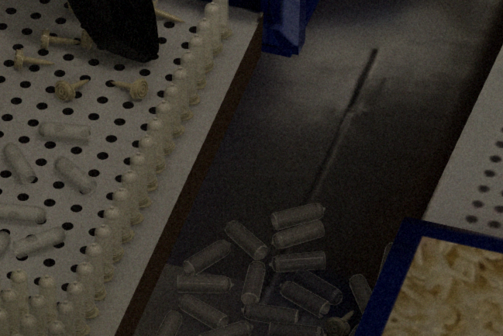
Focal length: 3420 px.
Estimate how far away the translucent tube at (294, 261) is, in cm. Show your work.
Real span ≈ 4.9 cm
Opposite edges: (269, 264), (325, 259)
Apparent span = sqrt((325 - 269)^2 + (264 - 259)^2) = 56 px
Distance from the camera = focal length * real span / apparent span = 3420 * 4.9 / 56 = 299.2 cm
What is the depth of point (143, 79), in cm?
307.5
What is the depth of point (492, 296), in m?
2.790
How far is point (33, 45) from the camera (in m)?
3.135
